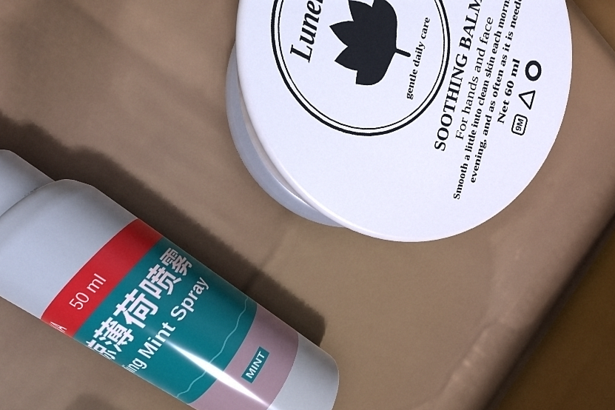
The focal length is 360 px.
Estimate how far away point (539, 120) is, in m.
0.076
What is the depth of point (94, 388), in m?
0.120
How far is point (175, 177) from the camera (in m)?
0.118
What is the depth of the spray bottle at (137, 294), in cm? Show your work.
True size ≈ 9.8 cm
Endpoints: (1, 215), (332, 408)
Size in pixels = √((332 - 1)² + (408 - 215)²) = 383 px
Distance = focal length × true size / size in pixels = 360 × 9.8 / 383 = 9.2 cm
